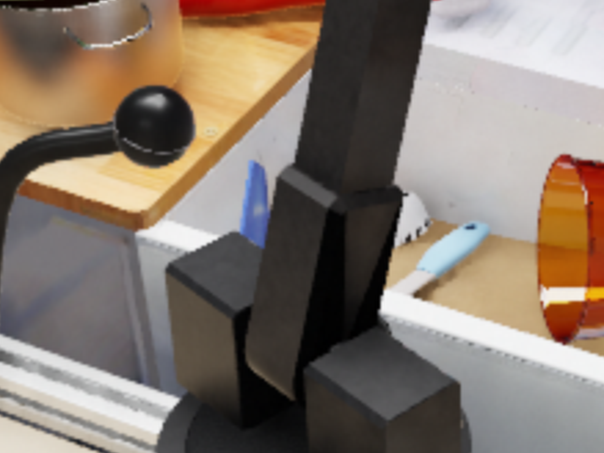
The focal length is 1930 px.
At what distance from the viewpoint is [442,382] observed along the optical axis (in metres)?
0.529

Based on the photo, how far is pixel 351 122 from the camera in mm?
520

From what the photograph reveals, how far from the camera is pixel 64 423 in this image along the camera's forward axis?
748mm

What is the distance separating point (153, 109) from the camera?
0.700 metres

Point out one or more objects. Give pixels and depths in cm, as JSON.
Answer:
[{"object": "orange container", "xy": [580, 291], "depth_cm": 88.9}]

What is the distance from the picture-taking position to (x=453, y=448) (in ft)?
1.778
